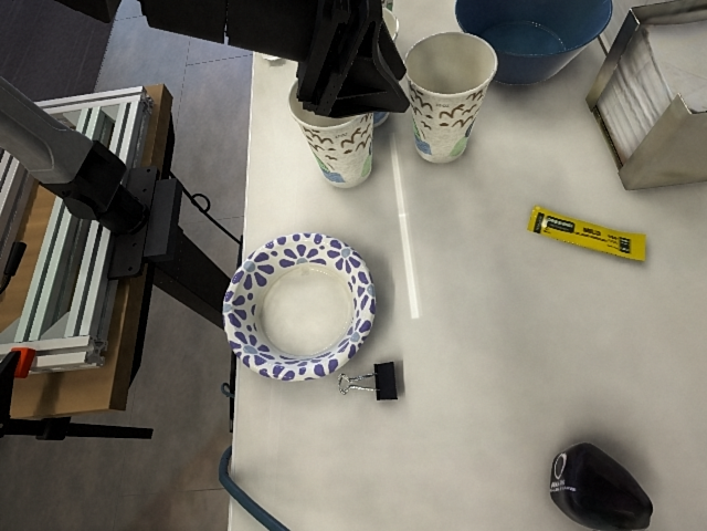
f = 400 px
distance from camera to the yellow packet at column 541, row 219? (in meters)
0.423 metres

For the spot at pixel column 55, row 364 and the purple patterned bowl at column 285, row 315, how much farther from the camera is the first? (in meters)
0.111 metres

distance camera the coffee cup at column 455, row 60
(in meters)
0.422 metres

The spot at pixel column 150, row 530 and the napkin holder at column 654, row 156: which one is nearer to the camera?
The napkin holder at column 654, row 156

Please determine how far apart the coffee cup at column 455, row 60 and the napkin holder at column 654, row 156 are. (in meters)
0.216 metres

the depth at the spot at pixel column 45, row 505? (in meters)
1.182 metres

